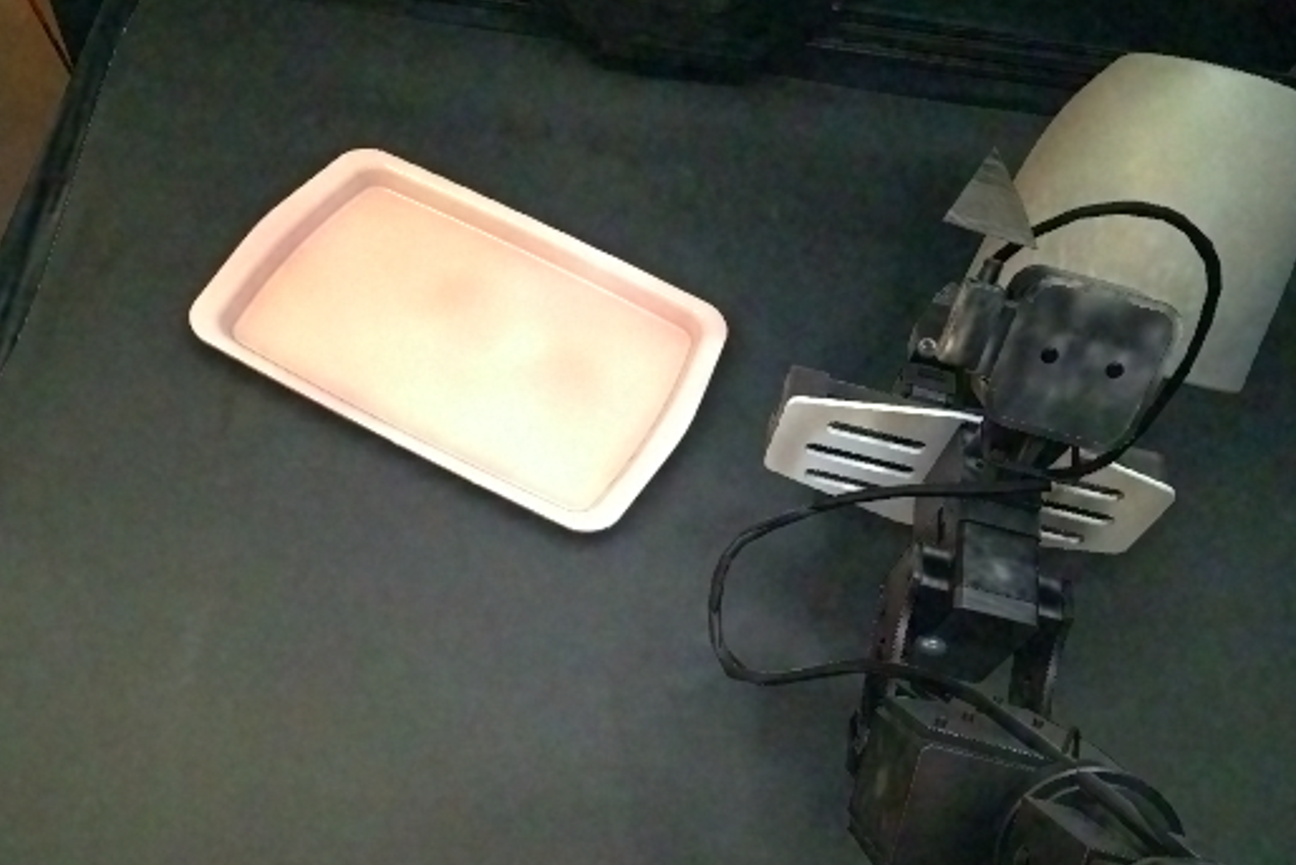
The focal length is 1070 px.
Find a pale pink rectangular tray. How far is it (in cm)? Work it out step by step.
Location: (374, 283)
Endpoints: (257, 227), (680, 438)
Size in pixels = √((680 - 257)² + (438 - 227)²) = 473 px
Actual size ≈ 22.6 cm
Distance from the camera = focal length × actual size / size in pixels = 1070 × 22.6 / 473 = 51.1 cm
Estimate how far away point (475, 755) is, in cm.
40.6
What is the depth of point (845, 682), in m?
0.442
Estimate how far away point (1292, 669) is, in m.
0.473
